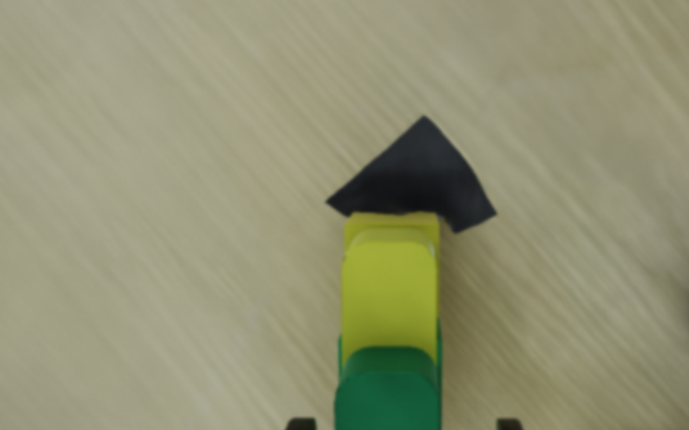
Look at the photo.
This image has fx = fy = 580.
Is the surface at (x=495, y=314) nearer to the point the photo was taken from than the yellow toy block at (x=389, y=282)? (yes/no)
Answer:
No.
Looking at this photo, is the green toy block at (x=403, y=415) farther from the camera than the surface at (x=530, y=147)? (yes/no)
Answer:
No.
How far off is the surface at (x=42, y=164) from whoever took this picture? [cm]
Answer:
Approx. 24.2 cm.
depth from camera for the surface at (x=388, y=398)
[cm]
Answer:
Approx. 15.8 cm.
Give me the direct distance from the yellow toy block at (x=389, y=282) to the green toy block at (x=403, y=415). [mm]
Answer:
Approx. 36 mm.
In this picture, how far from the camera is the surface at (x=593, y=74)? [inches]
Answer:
Approx. 8.3 in.
